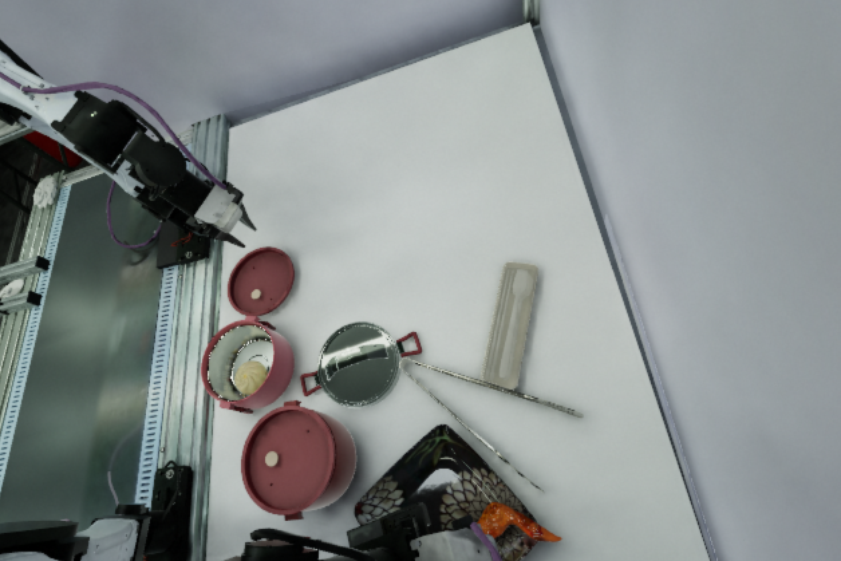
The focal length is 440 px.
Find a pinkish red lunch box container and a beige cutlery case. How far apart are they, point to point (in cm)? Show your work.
Pinkish red lunch box container: at (220, 350), depth ≈ 79.8 cm
Beige cutlery case: at (514, 322), depth ≈ 66.9 cm
Offset across the image ≈ 49.7 cm
Depth offset = 79.8 − 66.9 = 12.9 cm
Total distance = √(offset across the image² + depth offset²) = √(49.7² + 12.9²) = 51.3 cm
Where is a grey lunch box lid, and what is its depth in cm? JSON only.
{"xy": [355, 352], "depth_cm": 70.3}
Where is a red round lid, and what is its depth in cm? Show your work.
Pixel: (299, 473)
Opposite edges: (288, 405), (288, 515)
Apparent span = 515 − 405 = 110 px
Physical span ≈ 14.6 cm
Depth = focal length × physical span ÷ apparent span = 440 × 14.6 ÷ 110 = 58.4 cm
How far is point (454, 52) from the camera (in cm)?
92.8
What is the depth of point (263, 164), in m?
0.99
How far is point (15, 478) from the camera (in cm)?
89.4
